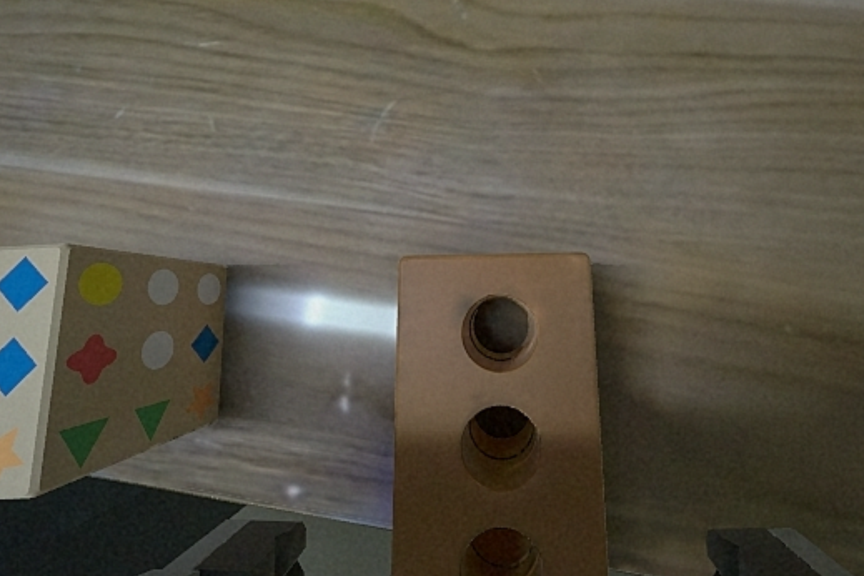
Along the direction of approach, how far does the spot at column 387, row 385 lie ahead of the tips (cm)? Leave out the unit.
6
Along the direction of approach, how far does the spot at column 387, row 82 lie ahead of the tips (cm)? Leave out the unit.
6
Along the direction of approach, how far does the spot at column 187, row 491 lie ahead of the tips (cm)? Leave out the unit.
6
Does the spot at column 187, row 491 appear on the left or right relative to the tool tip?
left
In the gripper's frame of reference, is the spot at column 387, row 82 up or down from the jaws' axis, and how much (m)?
up: 0.14
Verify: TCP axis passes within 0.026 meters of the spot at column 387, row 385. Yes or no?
No
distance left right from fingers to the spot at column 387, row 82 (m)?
left: 0.05
